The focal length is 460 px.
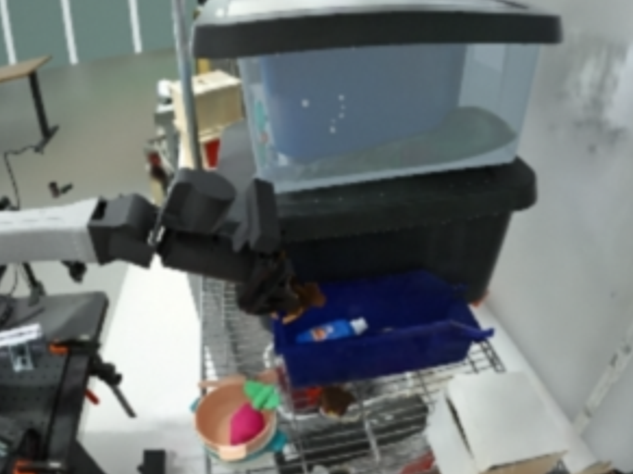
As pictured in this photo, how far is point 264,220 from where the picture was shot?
485 mm

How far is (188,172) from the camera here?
48.1cm

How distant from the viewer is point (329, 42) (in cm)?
49.2

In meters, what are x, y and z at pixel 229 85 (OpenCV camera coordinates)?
(-0.230, -0.388, 1.125)

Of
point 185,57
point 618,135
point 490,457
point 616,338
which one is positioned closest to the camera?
point 490,457

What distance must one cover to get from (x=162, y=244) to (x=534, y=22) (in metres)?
0.56

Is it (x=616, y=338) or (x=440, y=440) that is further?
(x=616, y=338)

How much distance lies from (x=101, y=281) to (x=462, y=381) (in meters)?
2.02

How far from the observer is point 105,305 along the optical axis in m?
0.89

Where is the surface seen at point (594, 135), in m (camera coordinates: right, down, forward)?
(0.785, -0.278, 1.098)

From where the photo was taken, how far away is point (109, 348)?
5.792 ft

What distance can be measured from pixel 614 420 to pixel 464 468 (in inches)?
39.75

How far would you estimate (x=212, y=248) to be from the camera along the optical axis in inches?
20.49

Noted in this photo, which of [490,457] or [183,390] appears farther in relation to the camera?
[183,390]

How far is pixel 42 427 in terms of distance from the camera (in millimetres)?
614

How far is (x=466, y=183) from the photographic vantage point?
2.349ft

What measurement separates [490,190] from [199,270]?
18.03 inches
